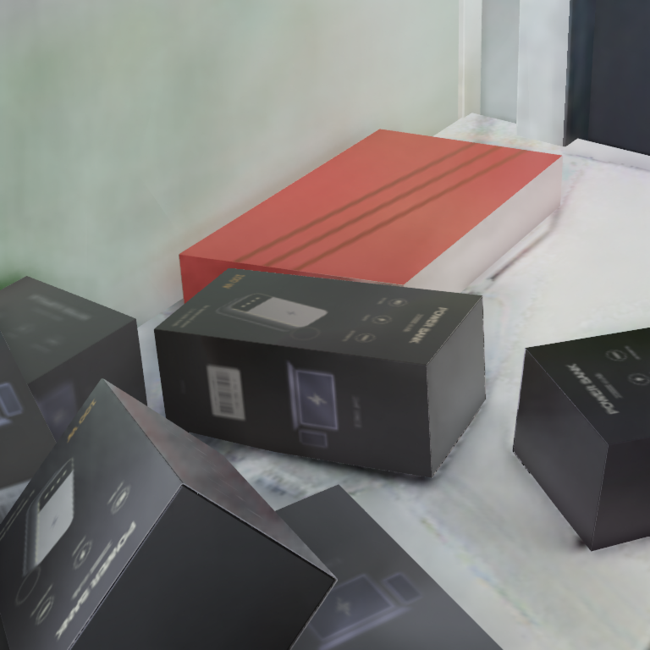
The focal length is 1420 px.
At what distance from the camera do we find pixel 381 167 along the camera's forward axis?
44.04 inches

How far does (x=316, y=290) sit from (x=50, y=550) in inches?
13.81

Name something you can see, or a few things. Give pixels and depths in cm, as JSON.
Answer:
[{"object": "black box", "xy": [238, 369], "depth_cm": 85.7}]

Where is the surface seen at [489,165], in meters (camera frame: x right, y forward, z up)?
(0.129, 1.113, 0.125)

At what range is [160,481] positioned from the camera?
21.03 inches

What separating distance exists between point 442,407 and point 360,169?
33.2 cm

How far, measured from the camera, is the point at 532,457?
83.6cm

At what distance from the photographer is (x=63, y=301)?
0.893 m

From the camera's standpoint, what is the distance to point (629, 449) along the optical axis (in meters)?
0.750

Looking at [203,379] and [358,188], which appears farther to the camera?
[358,188]

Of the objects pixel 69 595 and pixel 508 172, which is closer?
pixel 69 595

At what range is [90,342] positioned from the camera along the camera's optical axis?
0.849m

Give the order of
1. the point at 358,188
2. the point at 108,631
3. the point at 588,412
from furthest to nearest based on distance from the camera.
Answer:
1. the point at 358,188
2. the point at 588,412
3. the point at 108,631

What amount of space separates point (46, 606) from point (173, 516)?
7.9 centimetres

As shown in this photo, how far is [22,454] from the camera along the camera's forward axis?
72.2 cm

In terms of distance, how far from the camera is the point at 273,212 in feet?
3.472

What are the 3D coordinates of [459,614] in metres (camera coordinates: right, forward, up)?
(0.057, 0.598, -0.122)

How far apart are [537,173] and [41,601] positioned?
0.640 m
